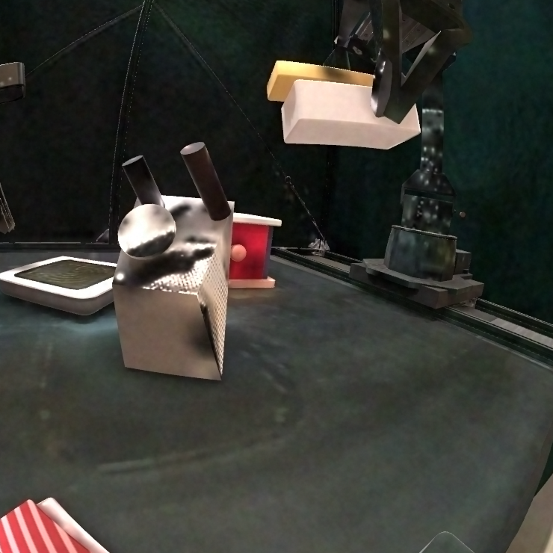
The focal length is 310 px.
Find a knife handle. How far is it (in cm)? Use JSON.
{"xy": [199, 174], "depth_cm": 18.0}
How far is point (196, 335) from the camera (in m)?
0.194
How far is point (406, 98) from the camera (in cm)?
10.9
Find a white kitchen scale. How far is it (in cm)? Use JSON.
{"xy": [72, 274], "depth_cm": 32.9}
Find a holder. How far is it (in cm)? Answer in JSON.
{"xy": [193, 261], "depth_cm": 19.0}
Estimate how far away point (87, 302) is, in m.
0.271
